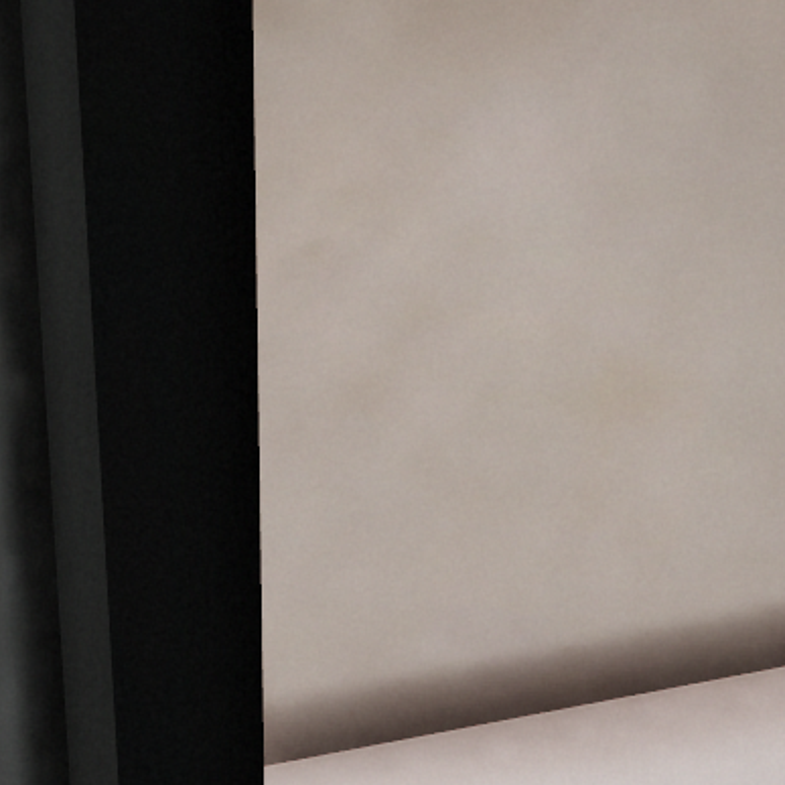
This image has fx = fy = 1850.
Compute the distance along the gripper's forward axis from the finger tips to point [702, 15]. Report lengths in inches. 5.6in
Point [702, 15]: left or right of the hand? right
